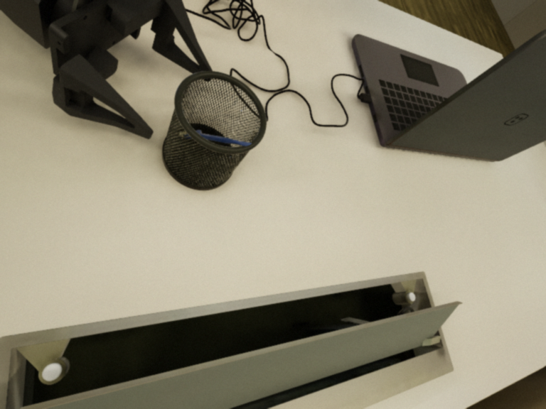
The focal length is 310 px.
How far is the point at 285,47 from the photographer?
502 millimetres

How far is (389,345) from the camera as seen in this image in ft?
1.222

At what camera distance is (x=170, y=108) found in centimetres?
36.9

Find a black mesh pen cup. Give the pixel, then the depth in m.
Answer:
(227, 153), 0.271 m

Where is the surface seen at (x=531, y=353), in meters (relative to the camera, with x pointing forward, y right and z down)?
(0.517, 0.438, 0.253)

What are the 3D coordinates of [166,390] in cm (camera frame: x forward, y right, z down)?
(23.2, -8.1, 14.1)

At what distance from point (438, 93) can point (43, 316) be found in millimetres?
747

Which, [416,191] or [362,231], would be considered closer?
[362,231]

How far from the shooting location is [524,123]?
511mm

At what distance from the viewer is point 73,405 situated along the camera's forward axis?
199mm

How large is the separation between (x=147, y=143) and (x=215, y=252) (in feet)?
0.471

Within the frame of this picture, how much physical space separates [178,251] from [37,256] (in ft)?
0.387

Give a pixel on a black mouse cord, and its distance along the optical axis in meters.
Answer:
(247, 19), 0.453 meters

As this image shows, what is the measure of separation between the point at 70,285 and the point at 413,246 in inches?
17.67

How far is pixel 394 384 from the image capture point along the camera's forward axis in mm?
375

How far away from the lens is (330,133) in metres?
0.481

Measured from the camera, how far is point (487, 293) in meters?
0.520

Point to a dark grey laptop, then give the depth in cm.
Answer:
[423, 101], 61.0 cm

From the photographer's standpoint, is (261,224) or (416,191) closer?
(261,224)
